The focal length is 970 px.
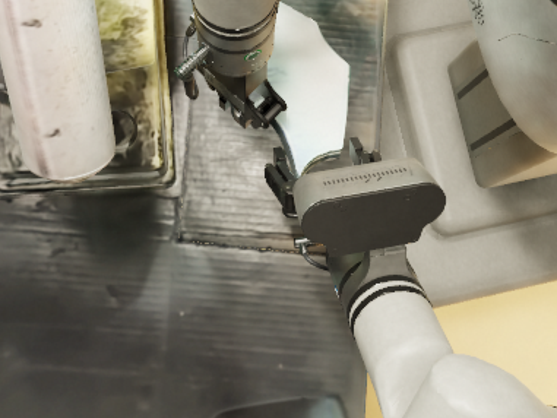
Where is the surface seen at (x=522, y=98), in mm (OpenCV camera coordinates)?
(177, -80, 705)

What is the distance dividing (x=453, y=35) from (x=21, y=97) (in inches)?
36.63

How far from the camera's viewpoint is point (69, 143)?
2.083 feet

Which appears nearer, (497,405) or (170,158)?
(497,405)

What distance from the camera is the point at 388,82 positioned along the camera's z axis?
1.447m

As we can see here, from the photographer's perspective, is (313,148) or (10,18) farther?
(313,148)

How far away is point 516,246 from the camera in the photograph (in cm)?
143.7

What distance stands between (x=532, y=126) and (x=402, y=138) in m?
0.707

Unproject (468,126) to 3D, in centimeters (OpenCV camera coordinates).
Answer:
(26.8, -11.6, 137.0)

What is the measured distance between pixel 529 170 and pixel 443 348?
0.663 meters

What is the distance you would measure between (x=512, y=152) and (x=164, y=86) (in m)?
0.497

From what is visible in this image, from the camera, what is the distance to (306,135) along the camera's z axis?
0.850m

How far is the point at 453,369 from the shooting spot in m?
0.564

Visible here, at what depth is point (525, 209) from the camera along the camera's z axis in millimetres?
1408

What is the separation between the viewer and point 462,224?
4.591ft

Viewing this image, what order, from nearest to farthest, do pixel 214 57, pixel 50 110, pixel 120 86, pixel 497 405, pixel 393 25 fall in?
pixel 497 405 < pixel 50 110 < pixel 214 57 < pixel 120 86 < pixel 393 25

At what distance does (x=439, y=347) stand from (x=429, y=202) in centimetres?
9.3

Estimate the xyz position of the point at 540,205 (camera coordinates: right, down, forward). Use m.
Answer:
(0.377, -0.006, 1.409)

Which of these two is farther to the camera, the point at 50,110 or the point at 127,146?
the point at 127,146

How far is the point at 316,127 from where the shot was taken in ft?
2.796

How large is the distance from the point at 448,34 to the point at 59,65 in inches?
36.57

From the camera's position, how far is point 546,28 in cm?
59.8

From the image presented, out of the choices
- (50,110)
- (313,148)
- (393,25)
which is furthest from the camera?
(393,25)
